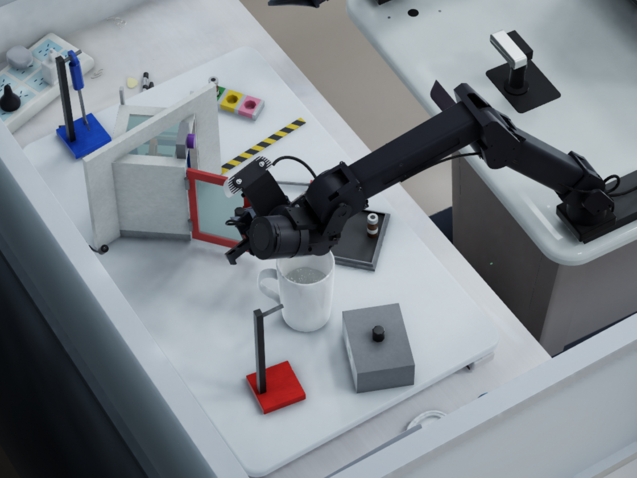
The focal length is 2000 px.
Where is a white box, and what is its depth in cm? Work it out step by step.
Location: (125, 176)
Opposite edges: (193, 91), (195, 238)
Apparent span = sqrt((195 - 193)**2 + (238 - 91)**2) = 147 px
Physical span ~ 23.2 cm
Distance from the camera = focal length * physical span / apparent span = 2000 * 23.2 / 147 = 315.6 cm
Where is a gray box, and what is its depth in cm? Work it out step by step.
Location: (381, 345)
Opposite edges: (369, 307), (388, 388)
Apparent span = sqrt((388 - 369)**2 + (388 - 307)**2) = 83 px
Physical span ~ 12.2 cm
Distance from the camera = focal length * physical span / apparent span = 2000 * 12.2 / 83 = 294.0 cm
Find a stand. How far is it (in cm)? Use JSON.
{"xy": [87, 144], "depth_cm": 319.3}
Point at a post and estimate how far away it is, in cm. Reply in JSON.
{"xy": [284, 388], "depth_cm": 286.9}
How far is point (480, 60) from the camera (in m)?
3.371
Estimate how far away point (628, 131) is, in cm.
325.4
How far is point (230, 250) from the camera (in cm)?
283.3
